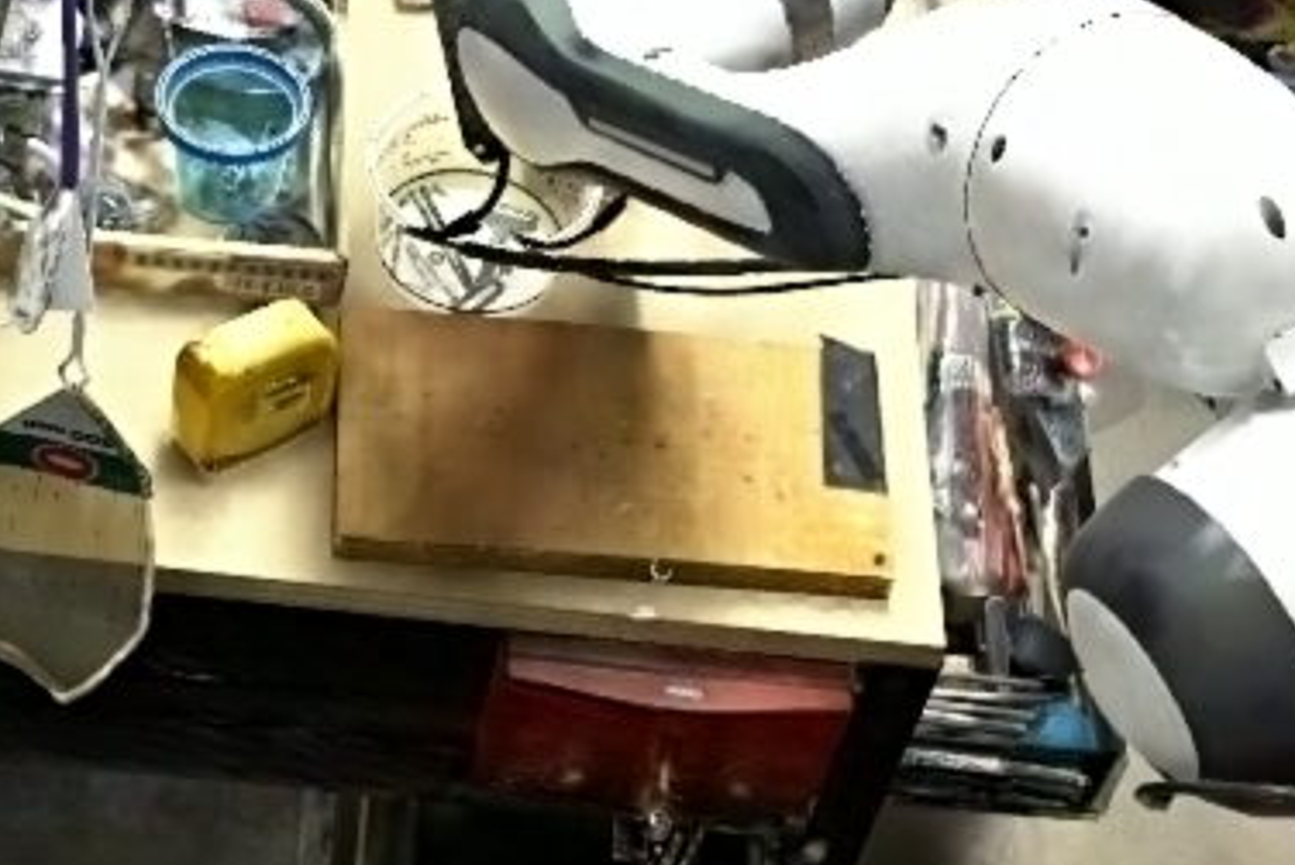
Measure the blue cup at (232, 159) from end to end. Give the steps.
True size ≈ 9.0 cm
Edges: (232, 45), (232, 224)
Size in pixels = 224 - 45 = 179 px
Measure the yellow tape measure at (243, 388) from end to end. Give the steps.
True size ≈ 8.7 cm
Edges: (168, 423), (337, 346)
Size in pixels = √((337 - 168)² + (423 - 346)²) = 186 px
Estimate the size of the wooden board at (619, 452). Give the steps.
True size ≈ 26.5 cm
Edges: (334, 434), (884, 469)
Size in pixels = √((884 - 334)² + (469 - 434)²) = 551 px
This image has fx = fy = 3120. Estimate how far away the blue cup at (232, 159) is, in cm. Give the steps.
Depth = focal length · true size / size in pixels = 3120 · 9.0 / 179 = 156.9 cm
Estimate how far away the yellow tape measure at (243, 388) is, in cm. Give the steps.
Depth = focal length · true size / size in pixels = 3120 · 8.7 / 186 = 145.9 cm
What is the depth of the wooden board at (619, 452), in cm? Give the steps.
Depth = focal length · true size / size in pixels = 3120 · 26.5 / 551 = 150.1 cm
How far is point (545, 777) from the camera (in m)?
1.50
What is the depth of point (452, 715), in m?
1.55
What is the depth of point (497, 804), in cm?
159.9
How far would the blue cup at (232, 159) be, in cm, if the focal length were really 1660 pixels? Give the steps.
Depth = focal length · true size / size in pixels = 1660 · 9.0 / 179 = 83.5 cm
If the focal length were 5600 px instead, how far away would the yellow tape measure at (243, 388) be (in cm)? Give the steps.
Depth = focal length · true size / size in pixels = 5600 · 8.7 / 186 = 261.9 cm
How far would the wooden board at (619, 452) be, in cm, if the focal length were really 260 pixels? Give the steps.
Depth = focal length · true size / size in pixels = 260 · 26.5 / 551 = 12.5 cm
